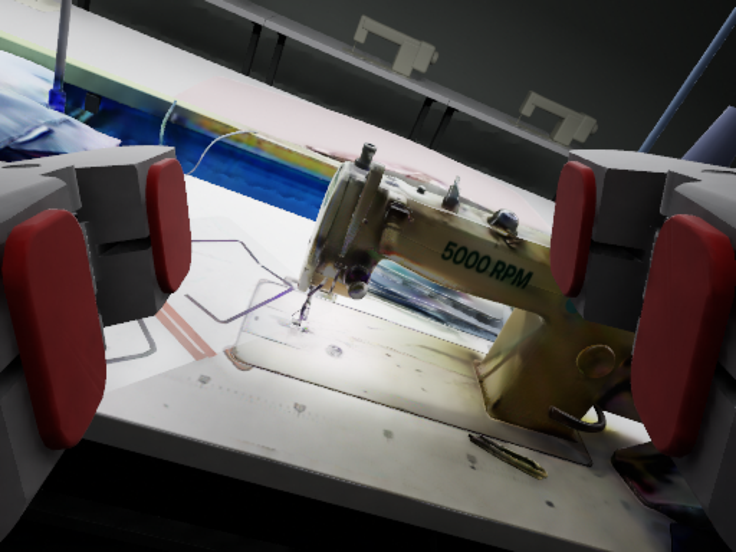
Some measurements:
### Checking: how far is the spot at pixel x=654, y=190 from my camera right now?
101 mm

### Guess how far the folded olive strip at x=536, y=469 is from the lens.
600 mm

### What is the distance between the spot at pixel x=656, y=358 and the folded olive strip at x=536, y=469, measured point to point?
592 mm

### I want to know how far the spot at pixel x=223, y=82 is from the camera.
1509 mm

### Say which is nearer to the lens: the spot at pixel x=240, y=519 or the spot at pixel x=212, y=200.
The spot at pixel x=212, y=200

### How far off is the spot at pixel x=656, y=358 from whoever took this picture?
72 mm

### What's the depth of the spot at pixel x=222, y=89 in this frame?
1414 mm

